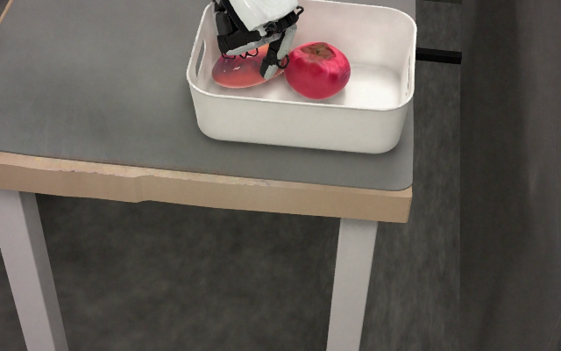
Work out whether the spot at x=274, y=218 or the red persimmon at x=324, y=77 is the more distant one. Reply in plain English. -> Of the spot at x=274, y=218 and the red persimmon at x=324, y=77, the camera is farther from the spot at x=274, y=218.
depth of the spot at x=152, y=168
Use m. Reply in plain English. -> The spot at x=152, y=168 appears at a camera distance of 1.25 m.
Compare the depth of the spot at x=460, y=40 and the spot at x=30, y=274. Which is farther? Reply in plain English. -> Of the spot at x=460, y=40 and the spot at x=30, y=274, the more distant from the viewpoint is the spot at x=460, y=40.
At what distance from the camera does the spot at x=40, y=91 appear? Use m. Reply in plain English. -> In camera coordinates, the spot at x=40, y=91 has a depth of 1.34 m.
